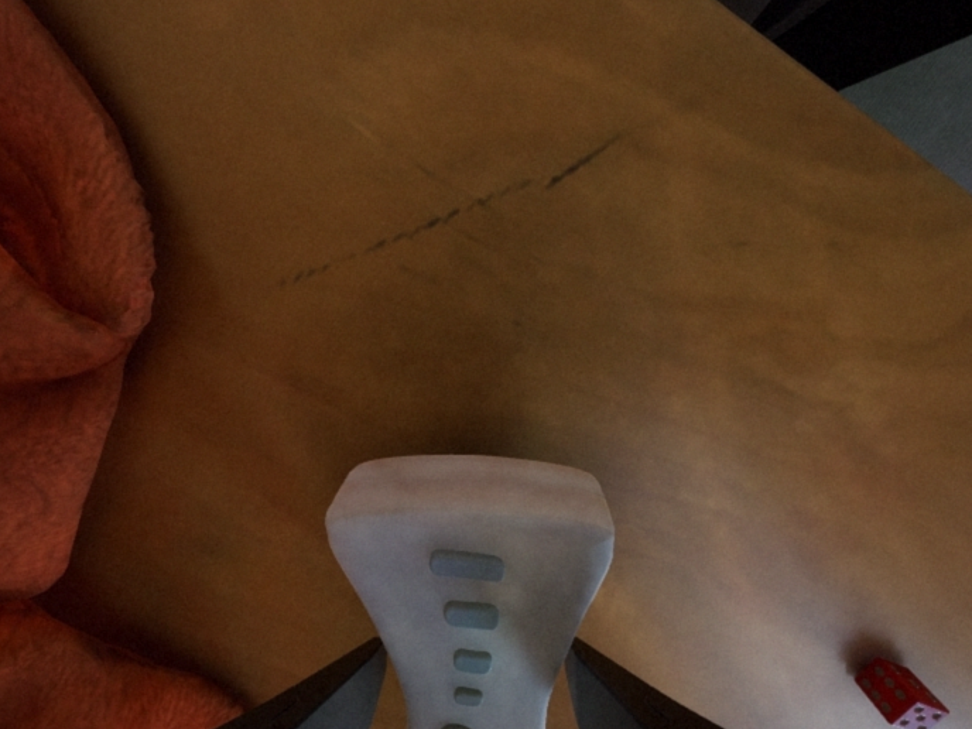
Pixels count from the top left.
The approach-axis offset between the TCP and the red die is 1.8 centimeters.
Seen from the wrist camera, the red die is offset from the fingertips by 15.2 centimeters to the right.
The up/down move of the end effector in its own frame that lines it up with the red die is 3.1 centimeters down.
